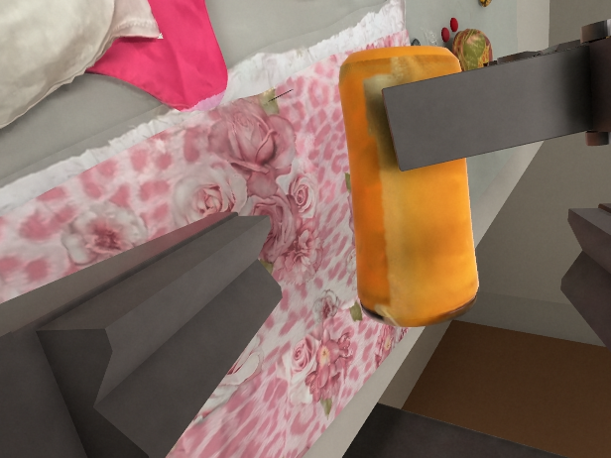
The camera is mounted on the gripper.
Prompt: How much further away from here is point (70, 248) than point (258, 309), in m? No need to be exact.
Response: 0.16

Prompt: What's the distance to point (34, 395) from the camera position, in m? No need to be exact.
Response: 0.06

Prompt: distance from camera to point (189, 220), in m? No need to be exact.
Response: 0.30

Prompt: How distant is point (70, 248) from point (487, 113), in m? No need to be exact.
Response: 0.22

Prompt: How far off is point (364, 368) from point (258, 309), in m? No need to be exact.
Response: 0.41

Prompt: What's the range from the camera to point (364, 368), in m? No need to be exact.
Response: 0.47

Prompt: Estimate the true distance between point (189, 220) and point (127, 439). [m] No need to be exact.
Response: 0.25

Prompt: I want to know how far point (487, 113) is from the camera. [m] No need to be exact.
Response: 0.11

